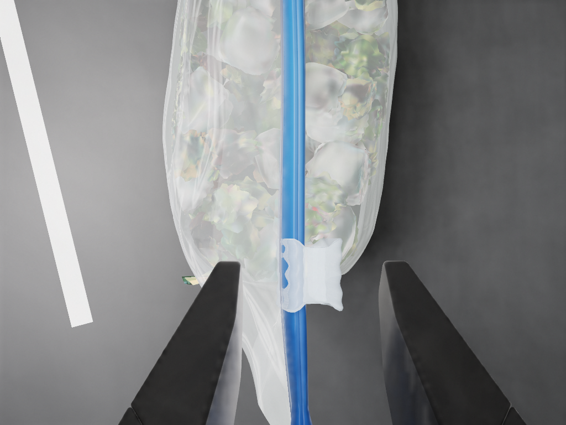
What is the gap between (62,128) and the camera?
270 mm

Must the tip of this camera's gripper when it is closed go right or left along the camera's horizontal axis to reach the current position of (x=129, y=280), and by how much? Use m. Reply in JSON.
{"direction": "left", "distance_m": 0.066}

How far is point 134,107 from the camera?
27.0 centimetres

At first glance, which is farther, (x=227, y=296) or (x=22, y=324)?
(x=22, y=324)

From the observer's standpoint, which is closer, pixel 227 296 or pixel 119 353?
pixel 227 296

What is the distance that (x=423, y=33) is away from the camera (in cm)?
27.0

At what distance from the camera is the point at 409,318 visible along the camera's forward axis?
0.342ft

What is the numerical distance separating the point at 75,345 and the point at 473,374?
207mm

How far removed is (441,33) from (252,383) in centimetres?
15.8

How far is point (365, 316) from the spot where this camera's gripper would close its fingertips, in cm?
15.0

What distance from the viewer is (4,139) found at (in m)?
0.27

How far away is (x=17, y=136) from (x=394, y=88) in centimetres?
15.2

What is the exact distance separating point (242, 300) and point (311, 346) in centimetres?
15.1

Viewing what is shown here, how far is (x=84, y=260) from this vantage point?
0.27m

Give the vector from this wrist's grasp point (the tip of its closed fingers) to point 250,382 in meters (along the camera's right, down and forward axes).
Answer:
(-0.018, 0.055, 0.144)

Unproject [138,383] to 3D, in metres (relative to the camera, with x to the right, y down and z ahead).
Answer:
(-0.057, 0.068, 0.267)

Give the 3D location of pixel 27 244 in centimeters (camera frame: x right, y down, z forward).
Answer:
(-10.2, 1.3, 26.9)

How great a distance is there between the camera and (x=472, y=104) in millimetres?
269

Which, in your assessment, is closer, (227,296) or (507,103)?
(227,296)

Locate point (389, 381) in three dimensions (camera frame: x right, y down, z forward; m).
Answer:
(0.018, 0.028, 0.113)

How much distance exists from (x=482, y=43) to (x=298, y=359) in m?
0.20

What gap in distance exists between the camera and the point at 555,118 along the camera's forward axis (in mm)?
268

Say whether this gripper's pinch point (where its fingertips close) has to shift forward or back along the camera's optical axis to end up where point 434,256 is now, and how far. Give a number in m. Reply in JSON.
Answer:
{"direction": "forward", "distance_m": 0.145}

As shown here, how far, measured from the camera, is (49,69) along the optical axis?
27.1 centimetres
